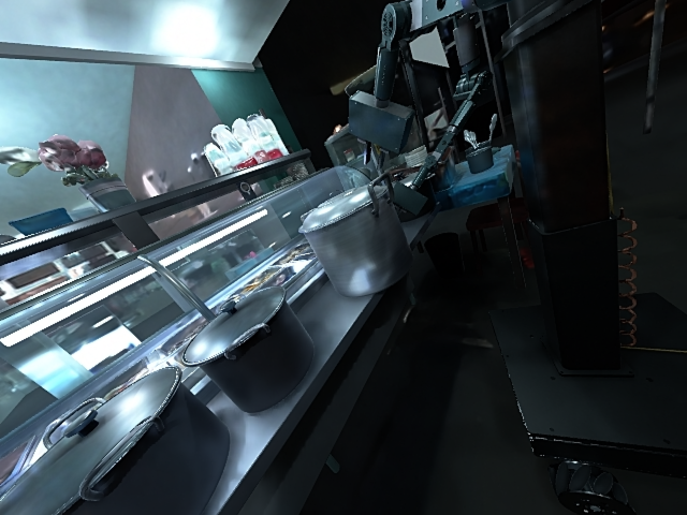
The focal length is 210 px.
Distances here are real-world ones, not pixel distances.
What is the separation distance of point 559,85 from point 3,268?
162.4 centimetres

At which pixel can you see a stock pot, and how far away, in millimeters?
(188, 443), 395 millimeters

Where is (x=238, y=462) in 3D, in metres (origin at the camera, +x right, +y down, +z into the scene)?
(-0.214, 0.419, 0.438)

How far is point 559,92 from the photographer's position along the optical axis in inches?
17.52

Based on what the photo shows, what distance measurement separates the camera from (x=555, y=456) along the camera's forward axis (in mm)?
667

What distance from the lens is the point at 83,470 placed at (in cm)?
30.6

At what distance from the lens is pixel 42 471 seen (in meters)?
0.337

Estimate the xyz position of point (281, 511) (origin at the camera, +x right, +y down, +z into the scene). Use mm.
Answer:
(-226, 930, 786)

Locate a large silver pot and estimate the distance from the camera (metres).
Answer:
[370, 245], 0.692 metres

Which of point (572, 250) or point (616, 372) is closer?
point (572, 250)

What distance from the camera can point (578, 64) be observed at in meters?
0.420

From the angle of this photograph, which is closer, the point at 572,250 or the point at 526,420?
the point at 572,250

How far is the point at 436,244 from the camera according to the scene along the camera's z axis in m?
1.827

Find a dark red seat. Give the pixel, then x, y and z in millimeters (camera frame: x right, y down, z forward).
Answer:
(487, 218), at (1062, -288, 1580)

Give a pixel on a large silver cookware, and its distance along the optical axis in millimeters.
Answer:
(346,206), 678 millimeters

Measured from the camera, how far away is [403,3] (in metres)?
0.358

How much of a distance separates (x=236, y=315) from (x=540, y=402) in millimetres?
982

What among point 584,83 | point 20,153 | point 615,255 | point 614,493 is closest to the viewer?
point 584,83

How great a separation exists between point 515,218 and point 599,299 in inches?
39.19

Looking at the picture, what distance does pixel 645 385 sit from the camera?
2.069 ft

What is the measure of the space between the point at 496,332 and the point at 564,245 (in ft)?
1.875
